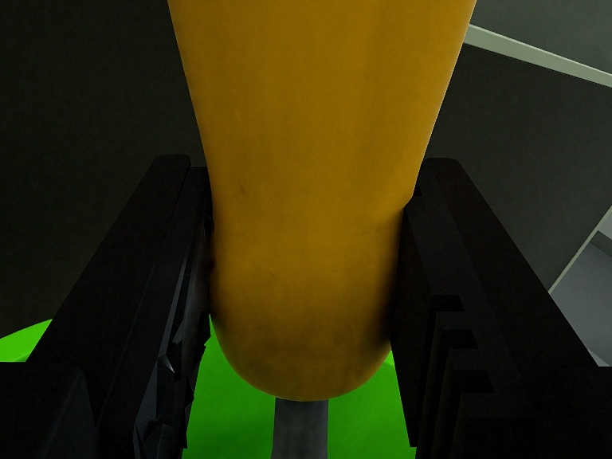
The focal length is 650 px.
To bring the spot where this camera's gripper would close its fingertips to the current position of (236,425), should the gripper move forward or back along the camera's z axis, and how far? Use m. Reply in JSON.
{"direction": "forward", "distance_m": 0.237}

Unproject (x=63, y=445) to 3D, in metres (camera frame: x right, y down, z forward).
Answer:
(-0.012, 0.010, 0.031)

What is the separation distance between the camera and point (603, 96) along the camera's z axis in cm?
109.1

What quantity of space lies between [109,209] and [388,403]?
0.926 ft

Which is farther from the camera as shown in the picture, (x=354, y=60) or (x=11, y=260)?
(x=11, y=260)

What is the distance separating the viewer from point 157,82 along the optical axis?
0.447m

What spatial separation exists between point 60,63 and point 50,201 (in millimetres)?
103

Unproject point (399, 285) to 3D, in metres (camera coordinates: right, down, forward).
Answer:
(0.009, 0.005, 0.062)

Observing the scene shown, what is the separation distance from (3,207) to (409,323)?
425 millimetres

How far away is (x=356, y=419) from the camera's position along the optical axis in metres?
0.309

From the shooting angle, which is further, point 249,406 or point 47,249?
point 47,249

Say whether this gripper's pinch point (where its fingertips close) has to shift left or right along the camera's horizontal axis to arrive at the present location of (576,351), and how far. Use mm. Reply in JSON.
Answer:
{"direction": "right", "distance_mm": 18}

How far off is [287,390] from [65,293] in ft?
1.593

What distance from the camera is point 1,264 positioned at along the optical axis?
0.453 m

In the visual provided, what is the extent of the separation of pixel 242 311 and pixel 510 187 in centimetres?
105.5

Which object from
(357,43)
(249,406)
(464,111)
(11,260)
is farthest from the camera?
(464,111)

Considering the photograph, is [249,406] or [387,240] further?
[249,406]

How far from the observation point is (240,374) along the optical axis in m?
0.071

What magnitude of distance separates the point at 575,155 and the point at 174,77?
0.942 metres

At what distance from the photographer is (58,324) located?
44mm

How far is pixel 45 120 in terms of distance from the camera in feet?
1.336

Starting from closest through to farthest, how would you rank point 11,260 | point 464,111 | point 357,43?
point 357,43, point 11,260, point 464,111

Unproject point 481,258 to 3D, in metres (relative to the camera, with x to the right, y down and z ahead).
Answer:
(0.014, 0.002, 0.052)

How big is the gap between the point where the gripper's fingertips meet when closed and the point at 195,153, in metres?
0.456

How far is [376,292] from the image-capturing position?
62 mm

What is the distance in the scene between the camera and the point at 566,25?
0.839m

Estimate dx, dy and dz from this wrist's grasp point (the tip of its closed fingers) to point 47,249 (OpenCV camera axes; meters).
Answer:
(-0.189, 0.016, 0.401)
